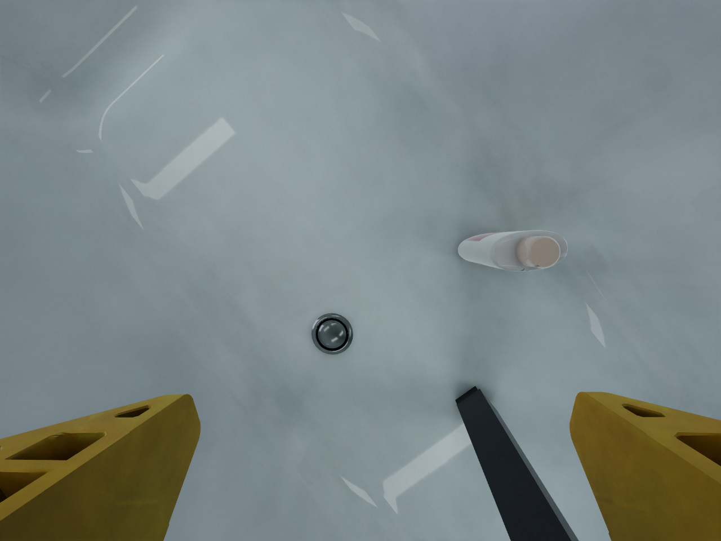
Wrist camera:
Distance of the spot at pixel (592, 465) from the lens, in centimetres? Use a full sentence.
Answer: Along the camera's viewing axis, the spot at pixel (592, 465) is 8.3 cm out.
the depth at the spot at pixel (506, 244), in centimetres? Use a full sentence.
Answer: Relative to the camera, the spot at pixel (506, 244) sits at a depth of 36.3 cm.
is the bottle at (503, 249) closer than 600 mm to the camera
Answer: Yes
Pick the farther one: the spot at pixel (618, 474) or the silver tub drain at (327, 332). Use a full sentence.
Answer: Comparing the silver tub drain at (327, 332) and the spot at pixel (618, 474), the more distant object is the silver tub drain at (327, 332).
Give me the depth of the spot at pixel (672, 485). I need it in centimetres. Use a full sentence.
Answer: The range from the camera to the spot at pixel (672, 485) is 6.1 cm.
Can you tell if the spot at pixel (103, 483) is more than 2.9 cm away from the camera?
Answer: Yes
